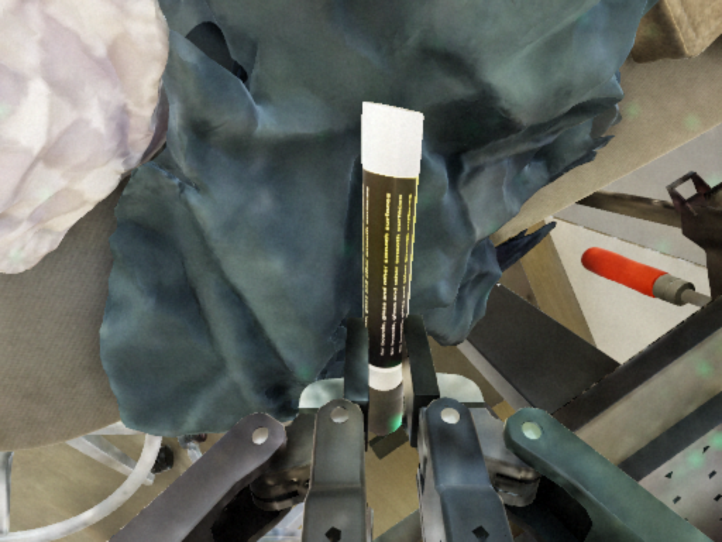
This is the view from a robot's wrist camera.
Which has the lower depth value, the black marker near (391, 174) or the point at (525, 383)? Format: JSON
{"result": "black marker near (391, 174)"}

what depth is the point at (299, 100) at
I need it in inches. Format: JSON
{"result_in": 4.7}

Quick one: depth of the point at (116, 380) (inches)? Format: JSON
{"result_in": 6.6}

